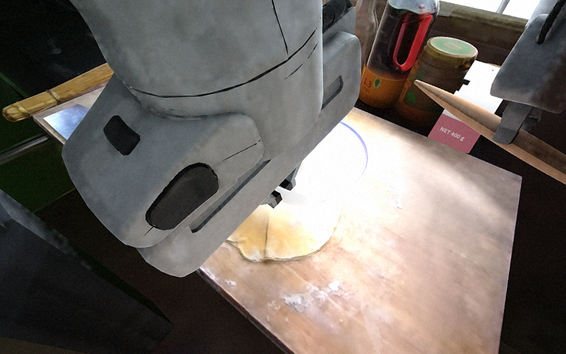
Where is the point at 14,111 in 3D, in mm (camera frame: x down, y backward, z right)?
(-125, -476, -512)

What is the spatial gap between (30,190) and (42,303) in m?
0.925

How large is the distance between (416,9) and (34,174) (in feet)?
4.764

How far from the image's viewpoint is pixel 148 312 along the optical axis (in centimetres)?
73.4

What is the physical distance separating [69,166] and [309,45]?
0.112 metres

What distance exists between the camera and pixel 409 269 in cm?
31.3

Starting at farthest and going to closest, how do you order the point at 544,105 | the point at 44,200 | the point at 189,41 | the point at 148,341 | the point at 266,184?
the point at 44,200 > the point at 148,341 > the point at 544,105 > the point at 266,184 > the point at 189,41

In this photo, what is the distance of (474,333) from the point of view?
269 mm

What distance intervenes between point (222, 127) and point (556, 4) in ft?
0.971

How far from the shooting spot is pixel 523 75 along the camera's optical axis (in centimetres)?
22.2

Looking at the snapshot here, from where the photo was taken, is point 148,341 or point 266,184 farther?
point 148,341

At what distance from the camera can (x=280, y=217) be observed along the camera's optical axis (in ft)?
1.160

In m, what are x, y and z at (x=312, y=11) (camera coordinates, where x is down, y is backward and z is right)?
(-0.055, -0.082, 0.010)

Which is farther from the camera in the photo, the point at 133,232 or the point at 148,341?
the point at 148,341

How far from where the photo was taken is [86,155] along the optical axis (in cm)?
10.5

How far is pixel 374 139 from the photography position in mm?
476

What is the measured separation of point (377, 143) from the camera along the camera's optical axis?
1.541 ft

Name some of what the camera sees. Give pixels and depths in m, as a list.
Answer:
- wooden rolling pin [552, 163]: 0.272 m
